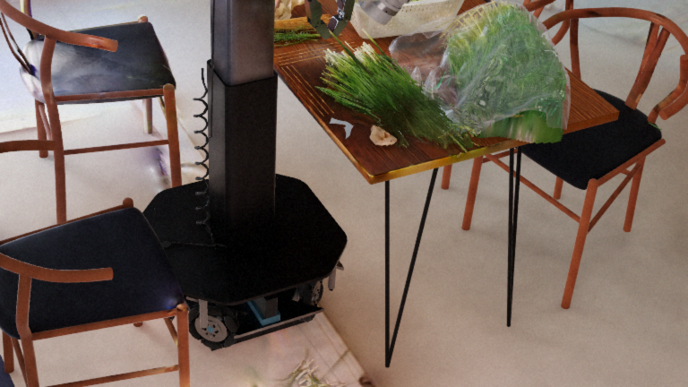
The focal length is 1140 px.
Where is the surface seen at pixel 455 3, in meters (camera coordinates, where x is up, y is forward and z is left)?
(0.508, 3.051, -0.298)

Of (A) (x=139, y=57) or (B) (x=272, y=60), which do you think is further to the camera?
(A) (x=139, y=57)

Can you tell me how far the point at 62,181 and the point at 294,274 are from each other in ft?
2.85

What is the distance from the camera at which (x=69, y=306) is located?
2616mm

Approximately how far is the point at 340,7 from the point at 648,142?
40.41 inches

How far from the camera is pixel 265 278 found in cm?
301.0

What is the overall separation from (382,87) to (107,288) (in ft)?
2.66

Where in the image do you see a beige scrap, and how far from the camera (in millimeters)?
[382, 140], 2654 millimeters

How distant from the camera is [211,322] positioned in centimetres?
307.4

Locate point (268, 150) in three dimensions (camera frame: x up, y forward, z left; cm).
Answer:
(11.0, 294.3, 19.5)

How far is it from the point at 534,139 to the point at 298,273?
737mm

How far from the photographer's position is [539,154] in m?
3.22

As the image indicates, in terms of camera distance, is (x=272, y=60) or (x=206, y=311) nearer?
(x=272, y=60)

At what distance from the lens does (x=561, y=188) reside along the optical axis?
12.368 ft

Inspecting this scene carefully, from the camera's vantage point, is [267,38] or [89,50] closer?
[267,38]

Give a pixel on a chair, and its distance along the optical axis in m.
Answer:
(87, 55), 3.495 m

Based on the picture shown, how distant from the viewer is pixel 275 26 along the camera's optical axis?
304.6 centimetres

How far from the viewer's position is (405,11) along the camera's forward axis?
3.01m

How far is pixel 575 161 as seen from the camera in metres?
3.18
